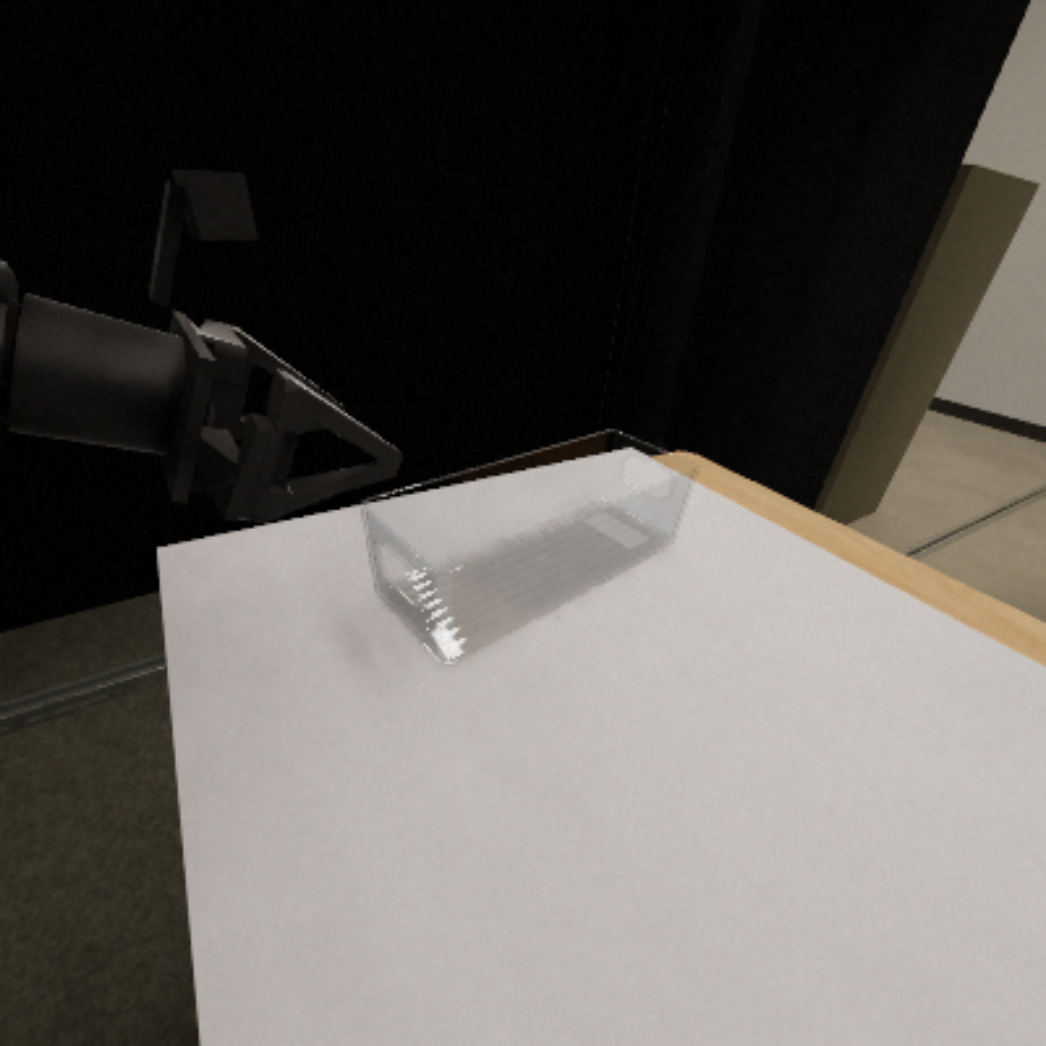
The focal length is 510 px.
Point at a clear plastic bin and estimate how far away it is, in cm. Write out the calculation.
Pixel: (503, 521)
Edge pixels: (376, 590), (687, 501)
Apparent span = √((687 − 376)² + (590 − 501)²) = 323 px
Actual span ≈ 25.2 cm
Depth = focal length × actual span / apparent span = 510 × 25.2 / 323 = 39.8 cm
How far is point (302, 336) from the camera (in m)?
1.253
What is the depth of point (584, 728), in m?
0.280
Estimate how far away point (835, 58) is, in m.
1.153
